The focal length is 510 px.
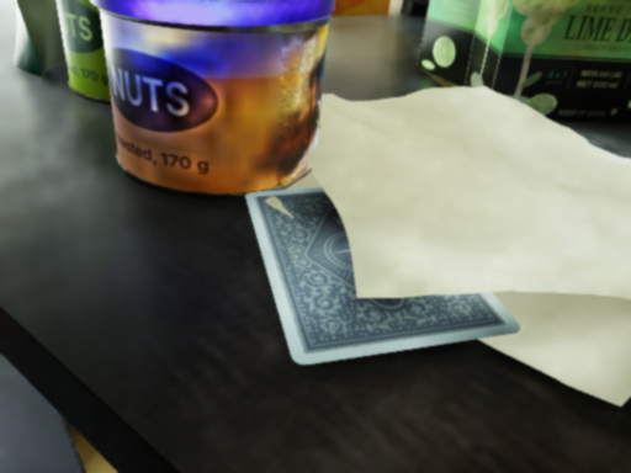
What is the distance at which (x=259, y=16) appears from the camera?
6.27 inches

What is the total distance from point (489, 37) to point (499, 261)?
19.6 centimetres

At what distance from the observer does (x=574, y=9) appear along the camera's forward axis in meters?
0.272

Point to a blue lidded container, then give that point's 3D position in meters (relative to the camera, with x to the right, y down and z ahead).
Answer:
(174, 134), at (-0.049, -0.035, 0.178)

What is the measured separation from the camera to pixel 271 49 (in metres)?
0.168

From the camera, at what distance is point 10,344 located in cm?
14.0

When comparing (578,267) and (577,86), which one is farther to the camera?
(577,86)

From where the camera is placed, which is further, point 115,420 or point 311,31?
point 311,31

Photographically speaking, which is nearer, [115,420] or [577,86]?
[115,420]

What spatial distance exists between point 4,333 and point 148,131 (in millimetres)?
80

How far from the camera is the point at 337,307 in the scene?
5.49 inches

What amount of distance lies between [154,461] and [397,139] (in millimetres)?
169

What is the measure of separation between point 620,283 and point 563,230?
0.092 feet

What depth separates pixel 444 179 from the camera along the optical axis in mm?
200

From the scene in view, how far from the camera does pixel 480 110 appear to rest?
0.844 feet

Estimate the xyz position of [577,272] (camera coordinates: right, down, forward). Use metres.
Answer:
(0.079, 0.011, 0.153)

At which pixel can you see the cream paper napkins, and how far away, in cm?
[482,148], 23.5 cm

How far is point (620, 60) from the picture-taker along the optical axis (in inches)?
11.43

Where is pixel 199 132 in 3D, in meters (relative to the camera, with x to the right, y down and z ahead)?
(-0.040, -0.036, 0.176)
